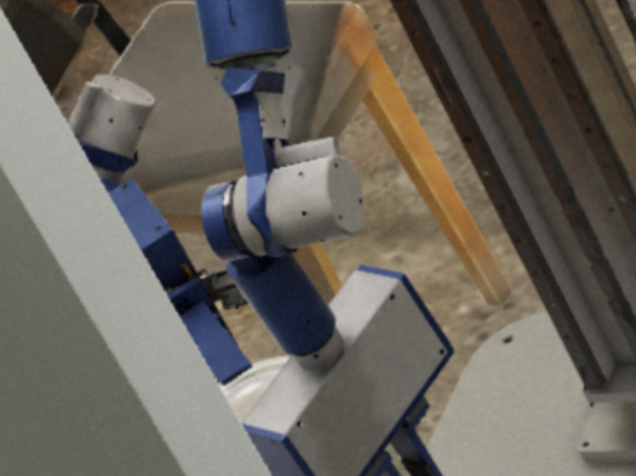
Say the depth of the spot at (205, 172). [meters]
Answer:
3.98 m
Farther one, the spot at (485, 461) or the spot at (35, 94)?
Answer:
The spot at (485, 461)
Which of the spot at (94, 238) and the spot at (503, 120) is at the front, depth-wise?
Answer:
The spot at (94, 238)
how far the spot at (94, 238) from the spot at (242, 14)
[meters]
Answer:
0.75 m
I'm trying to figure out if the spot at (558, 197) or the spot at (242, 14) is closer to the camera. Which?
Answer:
The spot at (242, 14)
